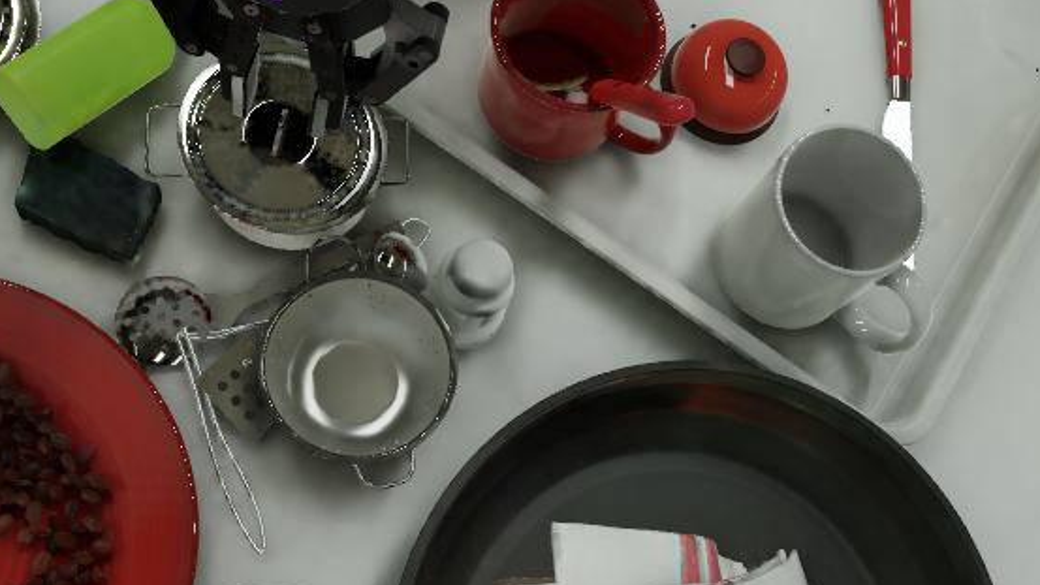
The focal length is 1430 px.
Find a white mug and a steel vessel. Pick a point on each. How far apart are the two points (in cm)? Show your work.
White mug: at (860, 207), depth: about 77.5 cm
Steel vessel: at (371, 373), depth: about 72.6 cm
Offset across the image: about 27.2 cm
Depth offset = 77.5 - 72.6 = 4.9 cm
Distance = sqrt(offset across the image^2 + depth offset^2) = sqrt(27.2^2 + 4.9^2) = 27.6 cm
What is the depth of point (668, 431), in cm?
75.1
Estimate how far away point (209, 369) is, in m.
0.71
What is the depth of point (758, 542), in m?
0.75
